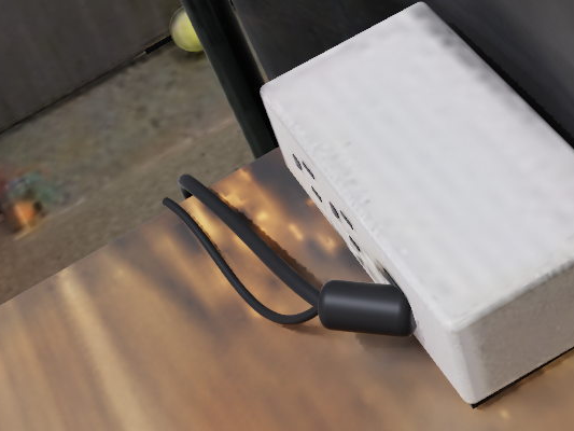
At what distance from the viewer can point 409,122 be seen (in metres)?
0.489

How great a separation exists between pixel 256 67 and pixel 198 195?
185 mm

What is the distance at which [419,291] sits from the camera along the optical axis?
0.440 m

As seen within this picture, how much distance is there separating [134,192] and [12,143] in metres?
0.237

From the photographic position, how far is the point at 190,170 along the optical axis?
72.78 inches

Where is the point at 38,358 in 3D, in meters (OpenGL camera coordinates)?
(-0.093, -0.053, -0.529)

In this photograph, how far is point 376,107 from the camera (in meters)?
0.498

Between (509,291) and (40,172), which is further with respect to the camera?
(40,172)

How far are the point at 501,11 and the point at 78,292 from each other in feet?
0.629

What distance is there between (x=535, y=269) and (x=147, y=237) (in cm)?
17.8

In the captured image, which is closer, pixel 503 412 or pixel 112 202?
pixel 503 412

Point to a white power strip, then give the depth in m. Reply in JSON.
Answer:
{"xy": [349, 124], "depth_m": 0.496}

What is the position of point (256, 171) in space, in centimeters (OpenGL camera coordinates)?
(-1.2, 1.7, -56.1)

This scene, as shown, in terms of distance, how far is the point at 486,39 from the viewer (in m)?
0.526

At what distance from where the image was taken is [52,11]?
6.308 ft

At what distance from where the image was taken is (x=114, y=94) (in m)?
1.991

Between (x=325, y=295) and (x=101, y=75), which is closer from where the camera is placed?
(x=325, y=295)

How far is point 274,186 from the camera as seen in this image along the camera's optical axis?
55.3 cm
